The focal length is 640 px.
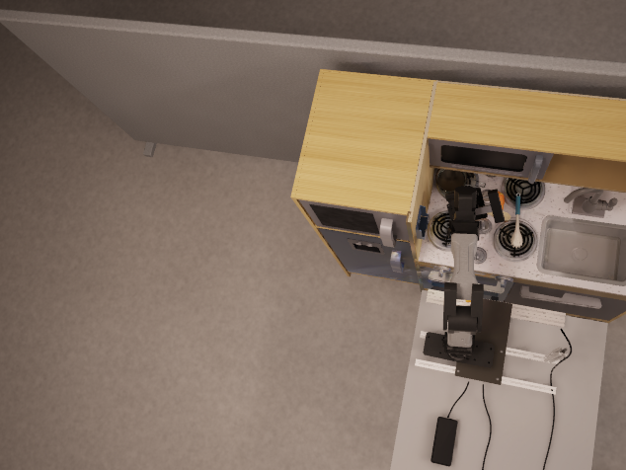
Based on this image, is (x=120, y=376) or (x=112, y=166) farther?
(x=112, y=166)

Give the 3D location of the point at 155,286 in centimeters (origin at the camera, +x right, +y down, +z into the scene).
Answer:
(-69.4, 22.8, 283.8)

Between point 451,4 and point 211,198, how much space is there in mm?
1396

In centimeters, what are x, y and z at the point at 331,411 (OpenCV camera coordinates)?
(7.2, 69.8, 255.5)

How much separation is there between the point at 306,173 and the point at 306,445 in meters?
1.304

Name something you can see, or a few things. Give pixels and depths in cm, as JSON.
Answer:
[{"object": "cooking utensil", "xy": [515, 241], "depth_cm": 194.5}, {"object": "tap spout", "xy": [566, 200], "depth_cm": 185.7}, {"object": "black box", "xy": [444, 429], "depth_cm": 184.7}, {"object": "microwave door", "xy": [529, 169], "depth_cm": 172.5}, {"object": "appliance door", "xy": [350, 217], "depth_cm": 175.7}]

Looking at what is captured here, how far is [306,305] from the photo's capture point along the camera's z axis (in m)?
2.685

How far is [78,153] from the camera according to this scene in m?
3.095

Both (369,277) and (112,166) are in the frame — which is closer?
(369,277)

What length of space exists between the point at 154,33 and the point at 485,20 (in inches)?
62.41

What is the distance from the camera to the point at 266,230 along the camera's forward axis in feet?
9.208

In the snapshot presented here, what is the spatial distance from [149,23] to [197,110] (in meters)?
0.547

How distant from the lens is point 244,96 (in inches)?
88.70

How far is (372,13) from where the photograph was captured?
2.983m

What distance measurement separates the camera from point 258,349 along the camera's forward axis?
8.783 feet

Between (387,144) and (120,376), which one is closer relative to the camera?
(387,144)

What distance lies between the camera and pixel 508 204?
2.015 m

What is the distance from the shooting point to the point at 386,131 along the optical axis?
1680 millimetres
